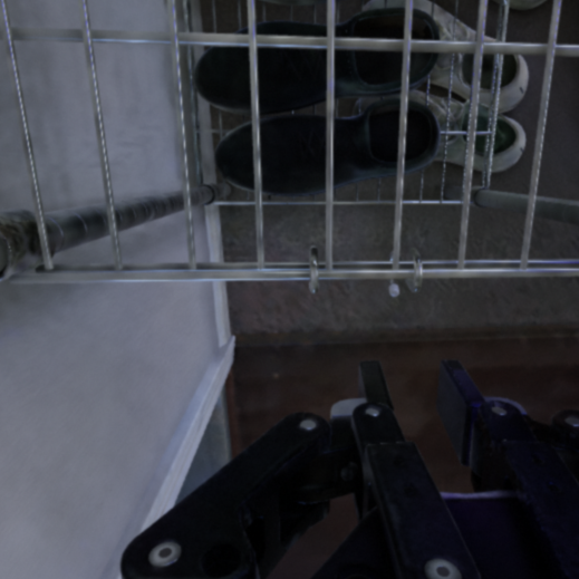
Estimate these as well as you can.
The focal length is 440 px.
From where the picture was taken, pixel <298, 85> is about 51.1 cm away.
Going straight from pixel <304, 446> to pixel <367, 556> covers 3.4 cm.
The estimated distance from pixel <257, 187> to pixel <504, 346> is 78.6 cm.
In this image, pixel <569, 349> is behind pixel <304, 446> by roughly 70.6 cm.
Pixel <504, 346> lies at roughly 81.8 cm from the camera.
Pixel <367, 556> is at a depth of 7.6 cm.
The estimated depth of pixel <158, 508> from the camera is 42.9 cm.
Measured from the camera, pixel <257, 187> is 18.8 cm away.
